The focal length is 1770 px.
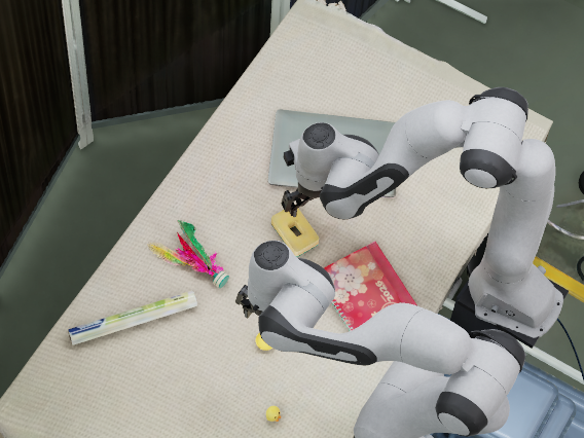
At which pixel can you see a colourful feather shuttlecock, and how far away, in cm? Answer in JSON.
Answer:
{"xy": [201, 266], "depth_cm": 411.4}

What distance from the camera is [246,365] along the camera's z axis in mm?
4046

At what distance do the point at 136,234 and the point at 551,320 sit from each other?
99.3cm

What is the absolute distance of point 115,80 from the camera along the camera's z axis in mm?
4894

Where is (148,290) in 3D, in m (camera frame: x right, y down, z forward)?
(-0.333, 0.166, 4.123)

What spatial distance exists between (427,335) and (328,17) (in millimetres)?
1404

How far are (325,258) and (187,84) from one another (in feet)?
3.329

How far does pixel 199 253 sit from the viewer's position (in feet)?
13.541

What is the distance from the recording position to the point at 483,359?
332.8 cm

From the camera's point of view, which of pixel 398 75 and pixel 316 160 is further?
pixel 398 75

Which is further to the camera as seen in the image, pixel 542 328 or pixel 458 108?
pixel 542 328

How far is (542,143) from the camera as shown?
3.612 m

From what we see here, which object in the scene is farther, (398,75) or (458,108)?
(398,75)

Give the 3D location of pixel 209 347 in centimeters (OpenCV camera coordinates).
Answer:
(-19.0, 29.3, 406.4)

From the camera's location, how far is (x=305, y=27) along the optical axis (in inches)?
176.29

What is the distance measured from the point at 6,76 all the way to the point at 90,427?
0.909 meters

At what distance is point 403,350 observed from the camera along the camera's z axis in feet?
10.920

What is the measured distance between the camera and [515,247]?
148.22 inches
